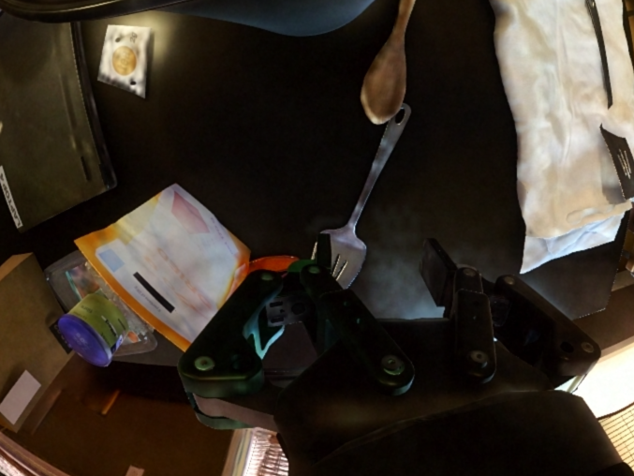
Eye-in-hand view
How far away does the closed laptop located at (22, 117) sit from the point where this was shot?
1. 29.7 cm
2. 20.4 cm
1
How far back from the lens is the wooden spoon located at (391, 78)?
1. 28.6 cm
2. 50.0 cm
1
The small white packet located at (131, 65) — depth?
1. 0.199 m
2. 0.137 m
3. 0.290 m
3
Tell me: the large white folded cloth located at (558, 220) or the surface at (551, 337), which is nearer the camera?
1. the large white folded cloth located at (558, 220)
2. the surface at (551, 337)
2
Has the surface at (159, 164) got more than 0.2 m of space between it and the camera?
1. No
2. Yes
2
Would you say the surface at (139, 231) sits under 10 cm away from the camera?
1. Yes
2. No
2
